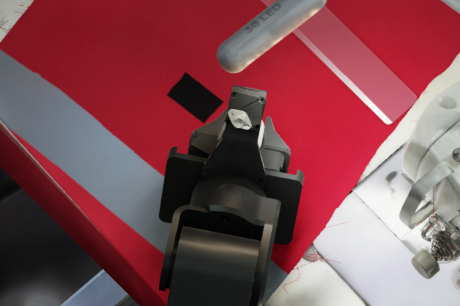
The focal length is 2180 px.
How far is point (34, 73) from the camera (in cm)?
175.5
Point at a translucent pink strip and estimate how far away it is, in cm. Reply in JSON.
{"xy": [378, 77], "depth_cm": 176.2}
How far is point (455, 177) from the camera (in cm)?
150.7
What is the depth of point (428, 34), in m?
1.78
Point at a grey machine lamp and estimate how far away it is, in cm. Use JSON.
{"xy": [262, 28], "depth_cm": 150.5}
